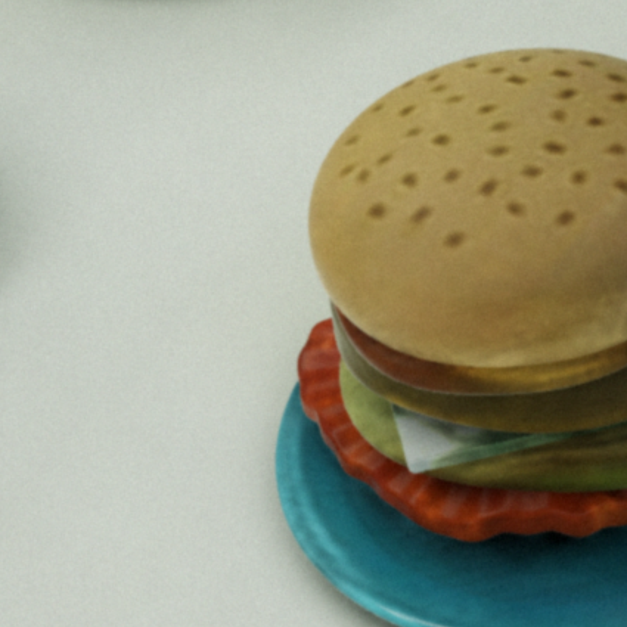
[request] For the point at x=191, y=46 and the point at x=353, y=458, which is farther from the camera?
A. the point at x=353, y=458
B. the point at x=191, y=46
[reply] B.
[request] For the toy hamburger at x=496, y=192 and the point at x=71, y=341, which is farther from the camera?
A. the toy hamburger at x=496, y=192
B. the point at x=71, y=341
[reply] B.
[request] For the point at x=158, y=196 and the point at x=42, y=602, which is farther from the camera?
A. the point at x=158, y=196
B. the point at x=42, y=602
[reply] A.
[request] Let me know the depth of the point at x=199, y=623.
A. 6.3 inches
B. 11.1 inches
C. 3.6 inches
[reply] B.
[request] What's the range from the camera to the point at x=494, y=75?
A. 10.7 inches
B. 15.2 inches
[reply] A.
